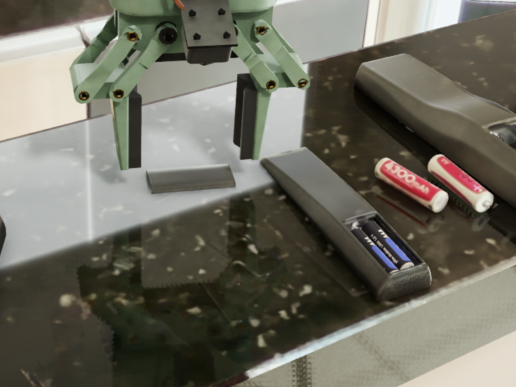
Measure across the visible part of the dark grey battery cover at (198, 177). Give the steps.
Real size ≈ 5.3 cm
Edges: (149, 181), (233, 175)
Size in pixels = √((233 − 149)² + (181 − 175)²) = 84 px
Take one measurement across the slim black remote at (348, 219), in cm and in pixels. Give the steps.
Real size ≈ 3.5 cm
Edges: (326, 240), (367, 202)
Size in pixels = √((367 − 326)² + (240 − 202)²) = 56 px
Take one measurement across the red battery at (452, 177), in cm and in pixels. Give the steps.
Real size ≈ 5.2 cm
Edges: (430, 159), (490, 207)
Size in pixels = √((490 − 430)² + (207 − 159)²) = 77 px
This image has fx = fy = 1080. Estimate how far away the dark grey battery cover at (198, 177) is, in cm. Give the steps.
Distance = focal length × real size / size in pixels = 1080 × 5.3 / 84 = 68.1 cm
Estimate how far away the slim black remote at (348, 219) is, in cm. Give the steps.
Distance = focal length × real size / size in pixels = 1080 × 3.5 / 56 = 67.5 cm
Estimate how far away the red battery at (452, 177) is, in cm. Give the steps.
Distance = focal length × real size / size in pixels = 1080 × 5.2 / 77 = 72.9 cm
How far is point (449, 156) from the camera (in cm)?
72.4
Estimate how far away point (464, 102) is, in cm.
74.0
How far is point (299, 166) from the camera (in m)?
0.687
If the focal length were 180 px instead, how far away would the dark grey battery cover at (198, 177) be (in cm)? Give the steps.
Distance = focal length × real size / size in pixels = 180 × 5.3 / 84 = 11.4 cm
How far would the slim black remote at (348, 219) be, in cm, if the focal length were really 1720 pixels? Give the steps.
Distance = focal length × real size / size in pixels = 1720 × 3.5 / 56 = 107.5 cm
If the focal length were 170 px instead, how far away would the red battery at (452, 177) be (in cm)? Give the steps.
Distance = focal length × real size / size in pixels = 170 × 5.2 / 77 = 11.5 cm
